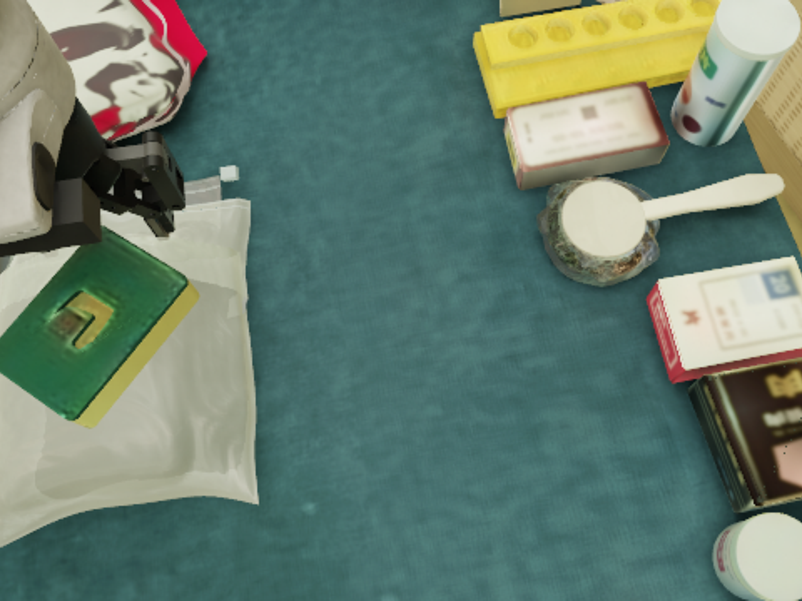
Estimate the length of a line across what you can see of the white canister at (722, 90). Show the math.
Physical size ≈ 5.3 cm
Edges: (688, 73), (751, 105)
Size in the image = √((751 − 688)² + (105 − 73)²) = 71 px
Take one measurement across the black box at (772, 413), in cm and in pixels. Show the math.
Physical size ≈ 9.0 cm
Edges: (756, 365), (801, 498)
Size in the image = √((801 − 756)² + (498 − 365)²) = 140 px
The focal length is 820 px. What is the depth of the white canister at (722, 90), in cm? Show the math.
Depth = focal length × physical size ÷ size in the image = 820 × 5.3 ÷ 71 = 61.2 cm
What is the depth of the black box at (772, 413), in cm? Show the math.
Depth = focal length × physical size ÷ size in the image = 820 × 9.0 ÷ 140 = 52.7 cm
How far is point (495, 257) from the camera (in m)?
0.631
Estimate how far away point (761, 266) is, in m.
0.591
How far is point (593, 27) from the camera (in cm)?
68.8
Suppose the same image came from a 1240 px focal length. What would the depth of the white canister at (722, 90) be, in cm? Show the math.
Depth = focal length × physical size ÷ size in the image = 1240 × 5.3 ÷ 71 = 92.6 cm
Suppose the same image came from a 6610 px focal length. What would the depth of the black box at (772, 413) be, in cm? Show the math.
Depth = focal length × physical size ÷ size in the image = 6610 × 9.0 ÷ 140 = 424.9 cm
